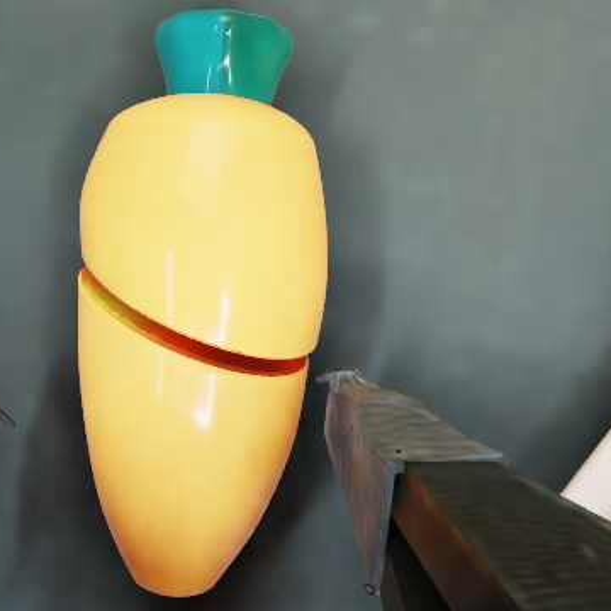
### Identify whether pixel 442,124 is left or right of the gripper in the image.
Right.

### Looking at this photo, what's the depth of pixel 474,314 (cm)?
About 14.9 cm.

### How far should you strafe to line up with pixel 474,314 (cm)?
5.1 cm right.

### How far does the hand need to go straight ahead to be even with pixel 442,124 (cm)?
About 4.0 cm.

